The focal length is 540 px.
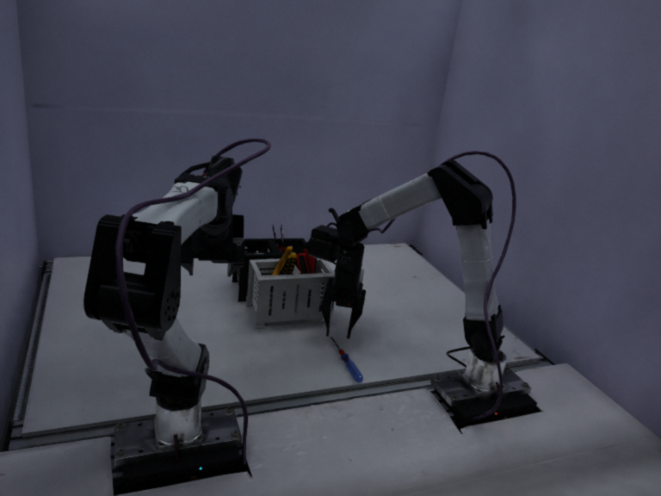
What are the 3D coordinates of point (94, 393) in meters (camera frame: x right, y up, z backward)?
(-0.444, -0.272, -1.018)

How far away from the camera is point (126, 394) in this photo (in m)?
1.02

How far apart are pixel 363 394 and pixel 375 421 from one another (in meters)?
0.10

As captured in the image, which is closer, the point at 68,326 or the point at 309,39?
the point at 68,326

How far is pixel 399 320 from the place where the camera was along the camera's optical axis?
1.40 m

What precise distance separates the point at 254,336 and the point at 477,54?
1.03m

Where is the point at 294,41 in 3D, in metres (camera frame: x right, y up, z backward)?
(-0.099, 0.572, -1.504)

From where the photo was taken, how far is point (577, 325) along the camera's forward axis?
1.27m

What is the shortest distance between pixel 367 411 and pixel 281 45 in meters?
1.00

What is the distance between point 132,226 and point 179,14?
3.049 feet

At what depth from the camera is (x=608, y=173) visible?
1174mm

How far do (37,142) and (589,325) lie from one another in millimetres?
1416

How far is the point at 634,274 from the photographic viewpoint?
1123 millimetres

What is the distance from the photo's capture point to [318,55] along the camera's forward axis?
154.3cm

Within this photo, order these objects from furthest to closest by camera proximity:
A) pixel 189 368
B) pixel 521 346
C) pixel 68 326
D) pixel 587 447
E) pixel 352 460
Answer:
pixel 521 346
pixel 68 326
pixel 587 447
pixel 352 460
pixel 189 368

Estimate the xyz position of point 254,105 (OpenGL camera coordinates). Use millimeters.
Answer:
(-215, 403, -1533)

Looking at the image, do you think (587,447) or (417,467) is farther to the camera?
(587,447)

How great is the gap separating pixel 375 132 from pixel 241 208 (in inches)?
19.01

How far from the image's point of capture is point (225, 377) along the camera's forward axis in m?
1.11

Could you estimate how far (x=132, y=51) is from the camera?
1371mm

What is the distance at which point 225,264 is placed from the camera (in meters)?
1.58

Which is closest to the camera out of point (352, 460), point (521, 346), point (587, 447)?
point (352, 460)

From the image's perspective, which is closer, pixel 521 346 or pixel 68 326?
pixel 68 326
